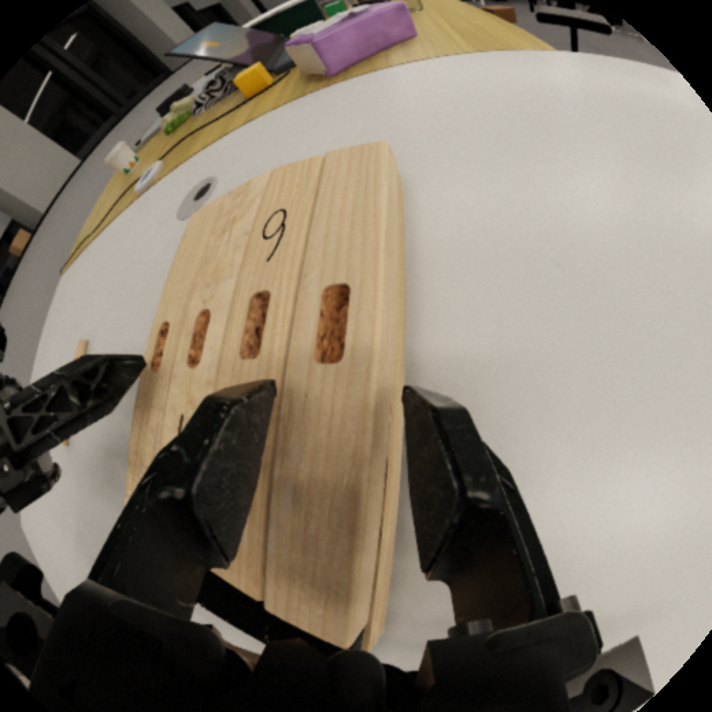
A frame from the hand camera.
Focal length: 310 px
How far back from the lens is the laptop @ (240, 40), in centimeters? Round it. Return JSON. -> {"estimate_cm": 35}
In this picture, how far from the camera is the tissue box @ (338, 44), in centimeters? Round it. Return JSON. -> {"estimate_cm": 23}
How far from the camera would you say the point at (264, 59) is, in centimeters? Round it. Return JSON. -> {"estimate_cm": 35}
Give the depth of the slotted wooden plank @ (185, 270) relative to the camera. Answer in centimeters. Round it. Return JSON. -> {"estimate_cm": 16}
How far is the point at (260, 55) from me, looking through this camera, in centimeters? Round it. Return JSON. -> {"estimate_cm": 35}
